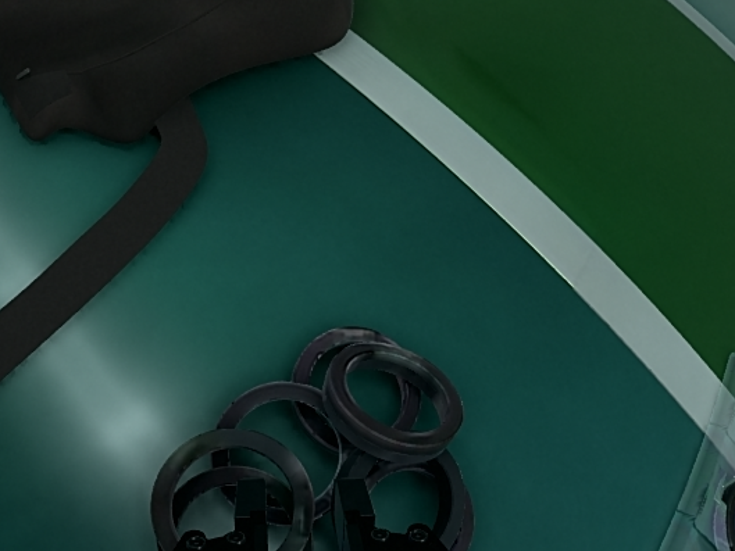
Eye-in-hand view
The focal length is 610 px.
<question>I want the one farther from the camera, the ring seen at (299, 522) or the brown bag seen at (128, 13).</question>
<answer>The brown bag.</answer>
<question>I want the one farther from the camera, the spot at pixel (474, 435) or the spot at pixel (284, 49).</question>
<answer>The spot at pixel (284, 49).</answer>
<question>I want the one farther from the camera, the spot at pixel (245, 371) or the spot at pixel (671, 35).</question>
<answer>The spot at pixel (671, 35).</answer>
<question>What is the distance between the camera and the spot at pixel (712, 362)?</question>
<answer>33.9cm.</answer>
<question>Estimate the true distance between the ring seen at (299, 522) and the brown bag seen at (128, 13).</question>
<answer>25.0cm.</answer>
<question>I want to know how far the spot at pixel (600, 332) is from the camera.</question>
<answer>32.1cm.</answer>
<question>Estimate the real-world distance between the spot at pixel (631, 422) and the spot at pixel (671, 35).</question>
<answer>41.8cm.</answer>
